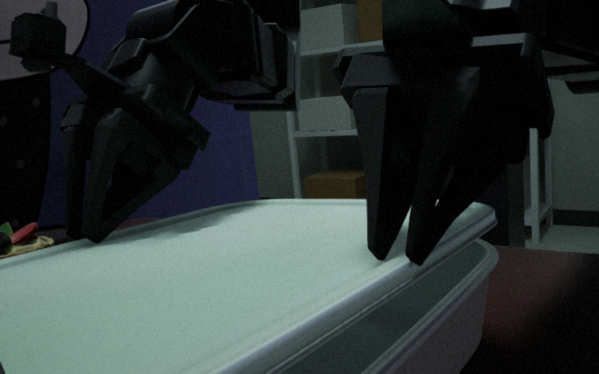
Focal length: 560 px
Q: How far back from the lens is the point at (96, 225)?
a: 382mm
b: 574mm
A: a
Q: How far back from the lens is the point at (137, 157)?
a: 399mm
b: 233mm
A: a
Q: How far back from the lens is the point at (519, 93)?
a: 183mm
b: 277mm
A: b
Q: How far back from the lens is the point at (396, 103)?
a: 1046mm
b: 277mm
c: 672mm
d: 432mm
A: b
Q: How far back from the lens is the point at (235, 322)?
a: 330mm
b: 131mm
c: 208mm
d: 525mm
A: c
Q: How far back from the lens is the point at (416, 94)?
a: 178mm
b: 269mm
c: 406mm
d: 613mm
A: b
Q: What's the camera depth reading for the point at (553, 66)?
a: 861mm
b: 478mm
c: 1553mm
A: b
